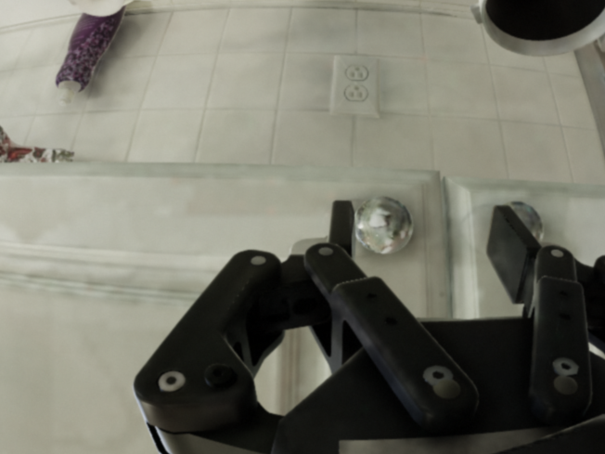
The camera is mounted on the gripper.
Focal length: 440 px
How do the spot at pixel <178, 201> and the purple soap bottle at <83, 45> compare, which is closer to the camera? the spot at pixel <178, 201>
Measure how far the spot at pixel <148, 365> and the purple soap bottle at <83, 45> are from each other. 71.8 centimeters
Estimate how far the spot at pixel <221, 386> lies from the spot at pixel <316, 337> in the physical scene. 5.1 centimeters
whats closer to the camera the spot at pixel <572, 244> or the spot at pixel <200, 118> the spot at pixel <572, 244>
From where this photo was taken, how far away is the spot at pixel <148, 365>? 8.2 centimeters
